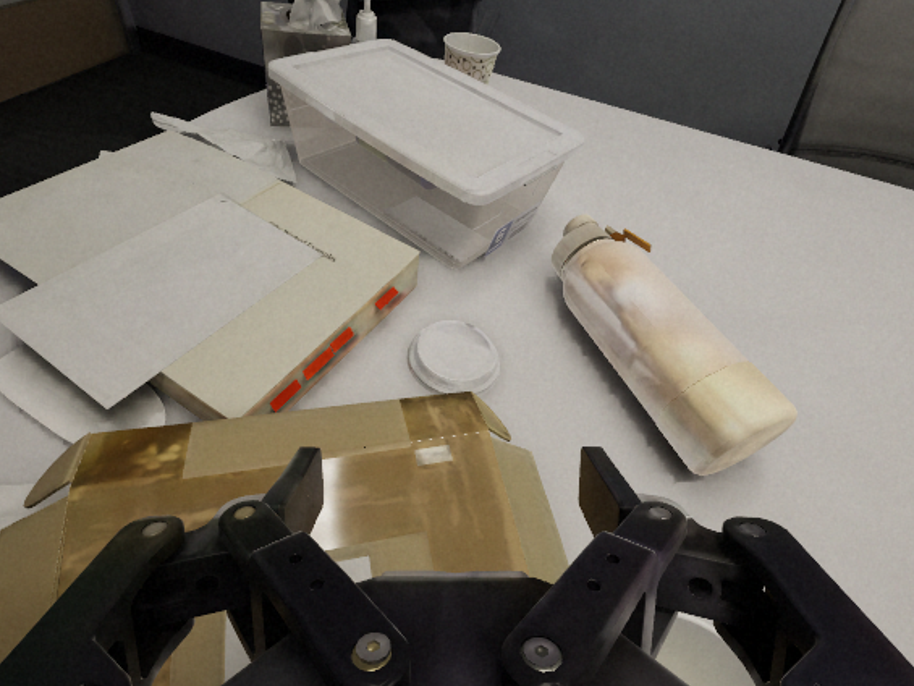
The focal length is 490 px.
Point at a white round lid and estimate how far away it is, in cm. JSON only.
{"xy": [455, 345], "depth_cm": 44.8}
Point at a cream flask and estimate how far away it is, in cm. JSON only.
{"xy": [638, 308], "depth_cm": 42.4}
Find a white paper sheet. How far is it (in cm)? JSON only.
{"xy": [164, 306], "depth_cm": 39.7}
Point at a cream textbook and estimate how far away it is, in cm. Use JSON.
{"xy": [243, 368], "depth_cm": 37.0}
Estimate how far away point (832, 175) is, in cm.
87.7
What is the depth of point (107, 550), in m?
0.103
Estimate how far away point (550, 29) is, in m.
1.782
